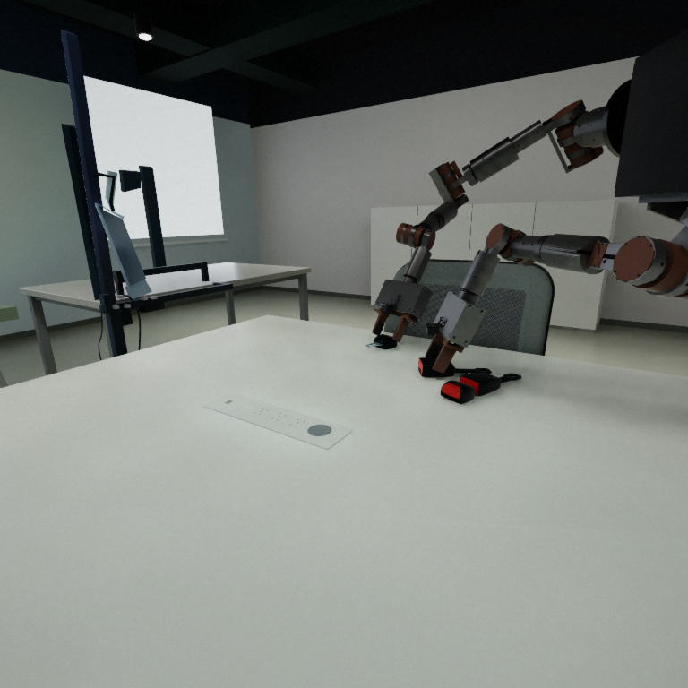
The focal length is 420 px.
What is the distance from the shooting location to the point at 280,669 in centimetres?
33.3

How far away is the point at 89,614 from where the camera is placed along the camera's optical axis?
382 millimetres

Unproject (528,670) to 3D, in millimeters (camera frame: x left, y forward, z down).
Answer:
(-144, 328, 254)

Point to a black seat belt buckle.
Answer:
[480, 384]

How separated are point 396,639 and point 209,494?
0.973 ft

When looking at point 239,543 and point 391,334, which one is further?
point 391,334

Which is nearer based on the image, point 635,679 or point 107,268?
point 635,679

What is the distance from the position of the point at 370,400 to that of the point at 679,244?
0.534m

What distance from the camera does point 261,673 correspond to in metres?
0.330

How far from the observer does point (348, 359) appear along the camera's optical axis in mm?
1055

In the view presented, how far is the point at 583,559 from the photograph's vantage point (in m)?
0.432

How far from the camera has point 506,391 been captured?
84.4 cm

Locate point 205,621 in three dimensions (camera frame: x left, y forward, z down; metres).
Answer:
(0.123, 0.374, 0.245)

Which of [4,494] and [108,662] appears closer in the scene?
[108,662]

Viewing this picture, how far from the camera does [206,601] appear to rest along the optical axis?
1.290ft

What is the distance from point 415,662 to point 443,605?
62 mm

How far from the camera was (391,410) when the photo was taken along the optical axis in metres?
0.773

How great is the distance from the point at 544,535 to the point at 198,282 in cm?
191.8
